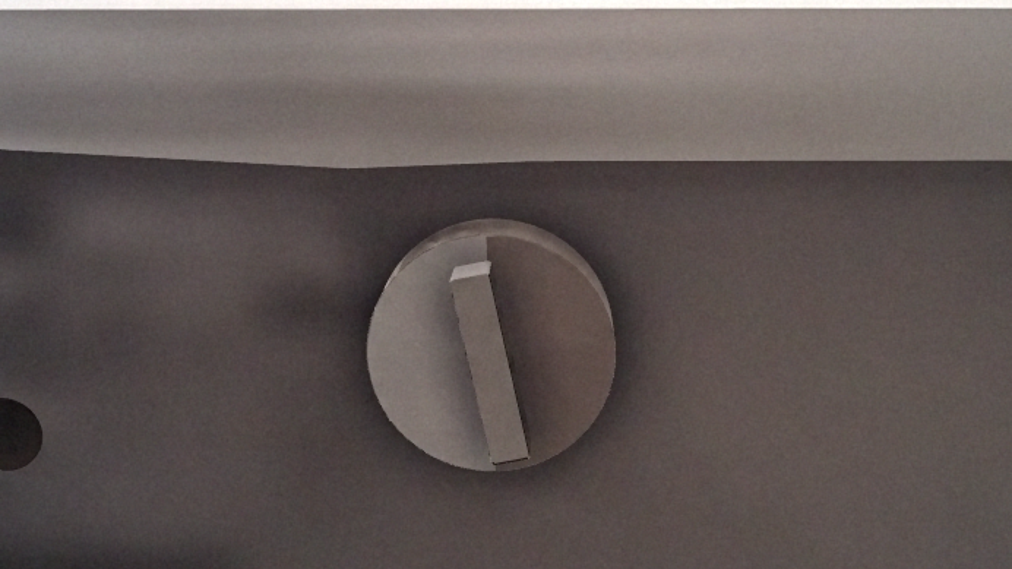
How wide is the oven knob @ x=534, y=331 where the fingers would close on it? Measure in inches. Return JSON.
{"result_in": 1.6}
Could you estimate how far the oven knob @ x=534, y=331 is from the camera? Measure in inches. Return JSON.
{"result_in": 8.6}
